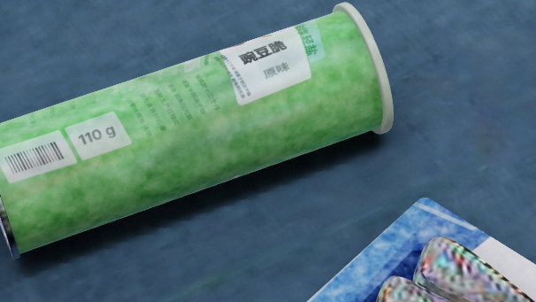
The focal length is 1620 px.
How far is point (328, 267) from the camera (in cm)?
79.5
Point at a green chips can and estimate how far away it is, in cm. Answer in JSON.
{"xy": [272, 91], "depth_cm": 79.5}
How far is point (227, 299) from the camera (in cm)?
78.5
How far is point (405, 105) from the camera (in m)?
0.865
